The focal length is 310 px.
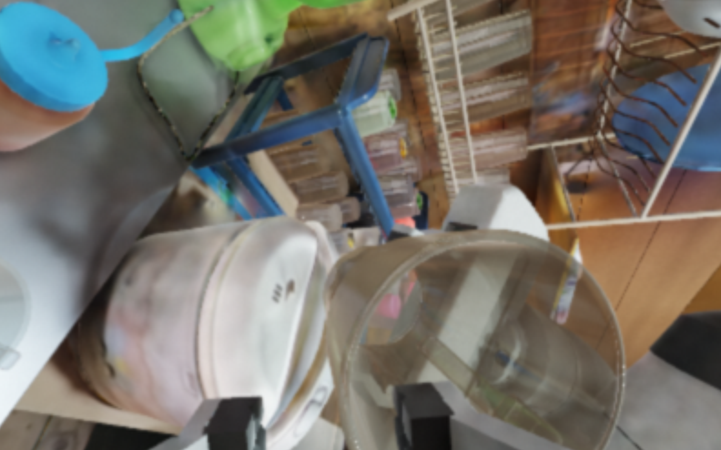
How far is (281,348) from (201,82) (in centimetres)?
39.9

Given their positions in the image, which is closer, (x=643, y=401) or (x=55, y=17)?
(x=55, y=17)

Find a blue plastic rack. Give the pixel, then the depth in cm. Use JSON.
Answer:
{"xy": [361, 44], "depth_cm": 53.0}

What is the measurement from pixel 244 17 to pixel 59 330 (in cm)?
43.2

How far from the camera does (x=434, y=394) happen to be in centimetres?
7.5

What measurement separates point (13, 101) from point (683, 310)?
1530mm

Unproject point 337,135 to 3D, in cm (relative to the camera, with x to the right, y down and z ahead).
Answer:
(-4.0, -12.3, 44.0)

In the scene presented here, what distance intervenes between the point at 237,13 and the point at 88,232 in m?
0.339

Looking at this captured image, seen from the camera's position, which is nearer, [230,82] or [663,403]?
[663,403]

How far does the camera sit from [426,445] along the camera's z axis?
0.066 metres

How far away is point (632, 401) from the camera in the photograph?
0.223 meters

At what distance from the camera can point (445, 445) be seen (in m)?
0.066

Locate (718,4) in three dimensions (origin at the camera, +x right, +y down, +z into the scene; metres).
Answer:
(0.308, -0.193, 0.331)

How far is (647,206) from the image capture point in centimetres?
50.0

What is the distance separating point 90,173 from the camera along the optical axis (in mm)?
286

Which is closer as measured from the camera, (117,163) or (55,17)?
(55,17)

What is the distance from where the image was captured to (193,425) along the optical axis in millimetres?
62

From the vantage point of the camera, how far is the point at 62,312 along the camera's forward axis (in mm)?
250
